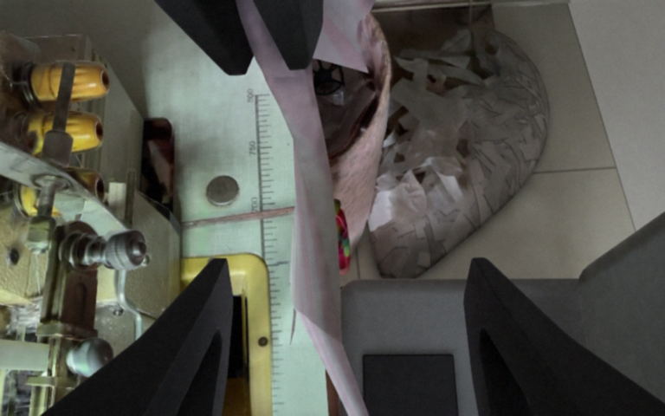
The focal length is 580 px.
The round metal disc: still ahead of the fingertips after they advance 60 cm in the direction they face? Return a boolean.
False

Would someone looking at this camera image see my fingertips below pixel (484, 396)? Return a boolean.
False

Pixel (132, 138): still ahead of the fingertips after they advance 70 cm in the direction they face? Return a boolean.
False

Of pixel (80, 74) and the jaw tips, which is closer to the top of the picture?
Pixel (80, 74)

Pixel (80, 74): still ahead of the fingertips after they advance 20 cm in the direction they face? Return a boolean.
False

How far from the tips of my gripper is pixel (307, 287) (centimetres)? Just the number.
2.6

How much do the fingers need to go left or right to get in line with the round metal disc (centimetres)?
9.2 to the left

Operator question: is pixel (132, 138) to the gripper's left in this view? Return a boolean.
True

